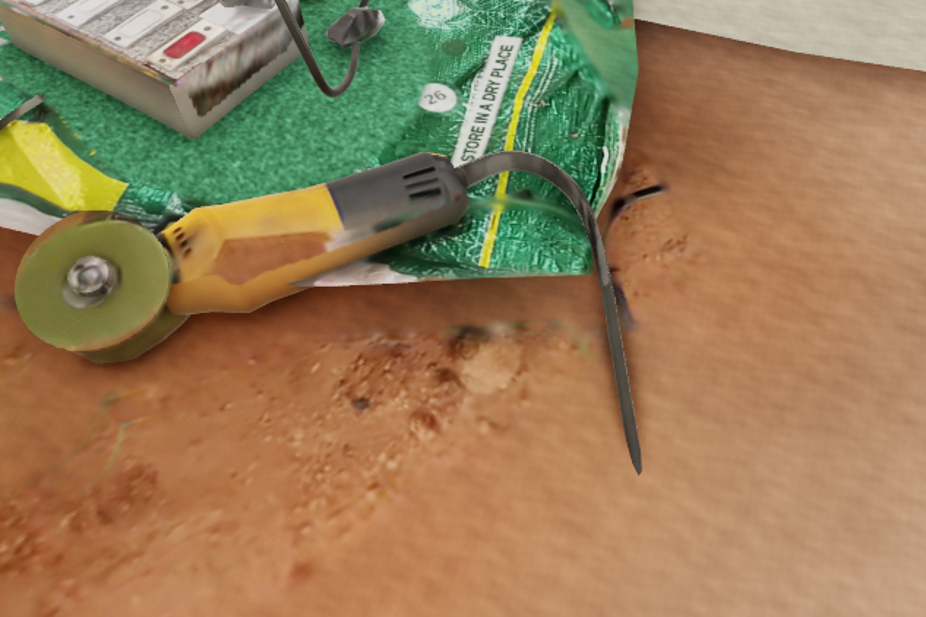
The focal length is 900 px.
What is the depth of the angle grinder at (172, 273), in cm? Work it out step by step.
True size ≈ 28.9 cm
Endpoints: (16, 301), (450, 225)
Size in pixels = √((450 - 16)² + (301 - 225)²) = 441 px
Depth = focal length × true size / size in pixels = 900 × 28.9 / 441 = 59.0 cm
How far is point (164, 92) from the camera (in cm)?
67.2
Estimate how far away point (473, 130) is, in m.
0.75
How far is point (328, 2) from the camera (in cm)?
83.3
